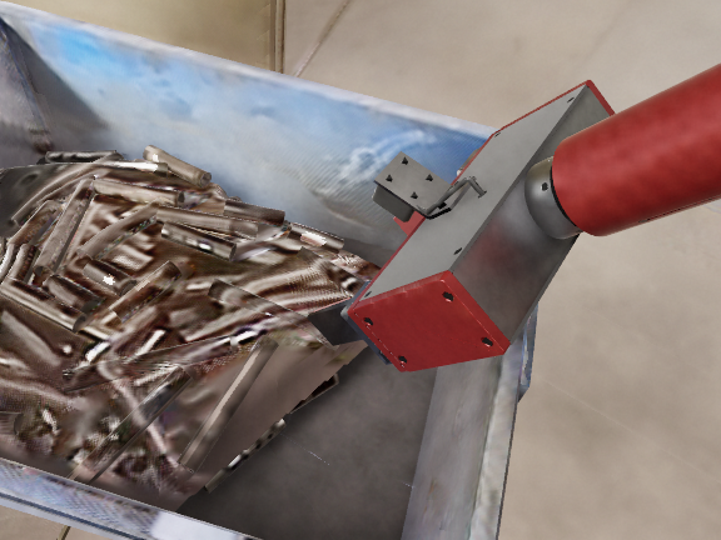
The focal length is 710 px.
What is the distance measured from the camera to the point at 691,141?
0.248 meters

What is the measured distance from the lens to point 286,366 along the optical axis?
1.676ft

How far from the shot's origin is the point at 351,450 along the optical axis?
533 millimetres

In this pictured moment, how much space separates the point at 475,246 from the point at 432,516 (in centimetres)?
23.9

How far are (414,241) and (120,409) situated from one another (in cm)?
24.8

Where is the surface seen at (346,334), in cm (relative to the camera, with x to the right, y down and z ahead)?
(-0.8, 3.7, 41.0)

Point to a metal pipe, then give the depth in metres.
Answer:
(208, 240), 0.531 metres

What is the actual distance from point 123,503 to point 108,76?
373 mm

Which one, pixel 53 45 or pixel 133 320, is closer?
pixel 133 320

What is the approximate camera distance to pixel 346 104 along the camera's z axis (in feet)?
1.811

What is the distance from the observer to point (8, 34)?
0.583m

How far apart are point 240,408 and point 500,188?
0.259 meters

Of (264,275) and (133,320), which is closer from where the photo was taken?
(133,320)

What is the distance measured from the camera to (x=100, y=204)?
56.4cm

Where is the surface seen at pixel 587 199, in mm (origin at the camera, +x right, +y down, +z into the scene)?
(92, -29, 288)

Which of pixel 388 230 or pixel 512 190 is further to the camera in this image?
pixel 388 230

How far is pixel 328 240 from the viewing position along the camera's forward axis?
1.964 feet

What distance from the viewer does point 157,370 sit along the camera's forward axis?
486 mm
